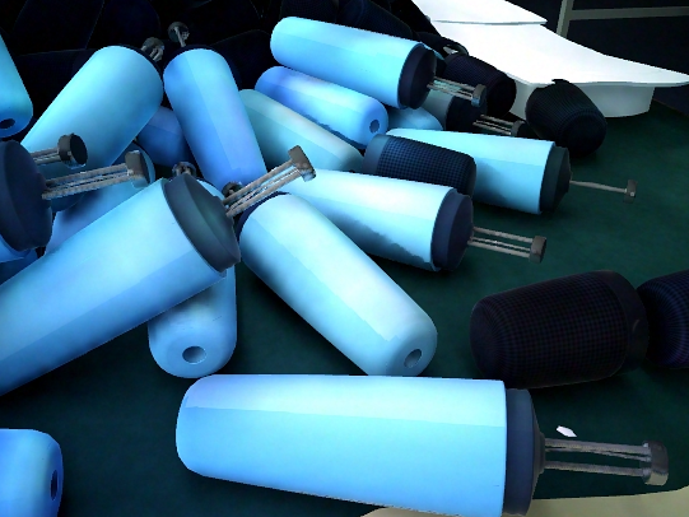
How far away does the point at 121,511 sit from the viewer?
18.2 cm

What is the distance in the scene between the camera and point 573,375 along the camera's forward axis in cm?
21.3

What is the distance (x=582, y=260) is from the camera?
301 mm

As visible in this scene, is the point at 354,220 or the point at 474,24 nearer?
the point at 354,220

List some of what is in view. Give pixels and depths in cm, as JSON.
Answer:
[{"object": "light blue cylinder", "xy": [404, 213], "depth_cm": 27.3}, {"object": "black mesh cap", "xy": [568, 315], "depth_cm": 20.9}]

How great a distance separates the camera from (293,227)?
25.0 centimetres

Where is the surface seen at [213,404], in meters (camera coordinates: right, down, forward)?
(-0.035, 0.039, 0.179)

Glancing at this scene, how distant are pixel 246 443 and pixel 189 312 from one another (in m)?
0.055

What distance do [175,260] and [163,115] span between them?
0.603 feet

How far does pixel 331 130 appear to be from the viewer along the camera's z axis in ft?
1.198

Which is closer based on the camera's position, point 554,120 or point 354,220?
point 354,220

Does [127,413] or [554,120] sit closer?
[127,413]

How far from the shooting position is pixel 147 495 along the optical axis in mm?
187

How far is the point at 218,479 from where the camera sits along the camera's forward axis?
192mm

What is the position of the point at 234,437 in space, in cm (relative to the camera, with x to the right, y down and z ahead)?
(-2.8, 4.6, 17.5)

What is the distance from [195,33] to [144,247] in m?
0.252

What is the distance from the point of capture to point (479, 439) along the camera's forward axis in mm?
163

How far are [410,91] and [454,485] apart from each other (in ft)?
0.778
